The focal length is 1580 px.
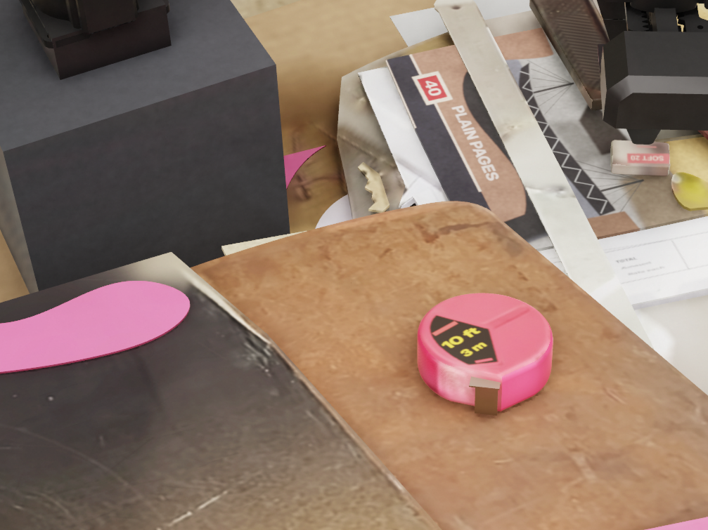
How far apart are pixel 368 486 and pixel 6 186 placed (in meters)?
0.284

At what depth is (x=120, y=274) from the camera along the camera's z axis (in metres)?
0.703

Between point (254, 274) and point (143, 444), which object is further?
point (254, 274)

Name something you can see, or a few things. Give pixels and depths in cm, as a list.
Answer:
- pink scrap (39,340): 66.4 cm
- eraser (634,159): 86.5 cm
- pink tape measure (502,337): 64.1 cm
- silver metal ruler (527,163): 87.5 cm

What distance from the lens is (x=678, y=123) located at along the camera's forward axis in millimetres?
730

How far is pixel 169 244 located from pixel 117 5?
137mm

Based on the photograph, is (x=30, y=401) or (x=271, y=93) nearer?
(x=30, y=401)

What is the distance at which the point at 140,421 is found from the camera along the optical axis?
0.625 meters

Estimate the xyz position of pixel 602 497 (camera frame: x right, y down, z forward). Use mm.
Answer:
(93, 87, 592)

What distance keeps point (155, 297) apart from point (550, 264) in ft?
0.589

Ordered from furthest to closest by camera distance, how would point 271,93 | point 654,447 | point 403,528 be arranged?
1. point 271,93
2. point 654,447
3. point 403,528

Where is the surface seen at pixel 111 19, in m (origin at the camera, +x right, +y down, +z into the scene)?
(-0.117, -0.119, 0.759)

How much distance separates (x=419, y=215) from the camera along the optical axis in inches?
29.71

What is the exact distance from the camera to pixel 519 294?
700 mm

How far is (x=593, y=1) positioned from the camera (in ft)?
3.262

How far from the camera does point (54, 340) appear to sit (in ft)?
2.177

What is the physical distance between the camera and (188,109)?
773mm

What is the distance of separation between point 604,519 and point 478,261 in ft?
0.567
